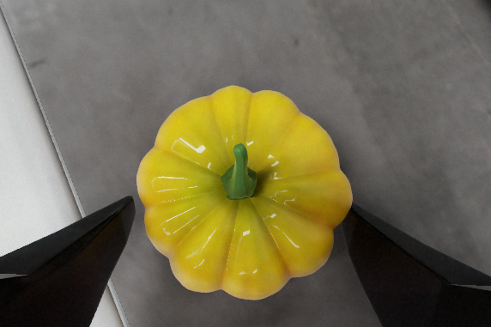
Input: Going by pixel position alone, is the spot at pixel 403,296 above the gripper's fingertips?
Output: No
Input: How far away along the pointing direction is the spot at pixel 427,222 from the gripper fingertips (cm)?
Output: 1.3 cm
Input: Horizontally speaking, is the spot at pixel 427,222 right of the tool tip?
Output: Yes
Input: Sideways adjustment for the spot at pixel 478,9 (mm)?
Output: Right 141 mm
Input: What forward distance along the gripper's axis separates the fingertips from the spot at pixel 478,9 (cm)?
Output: 8.4 cm
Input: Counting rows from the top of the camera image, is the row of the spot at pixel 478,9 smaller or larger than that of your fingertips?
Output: Smaller
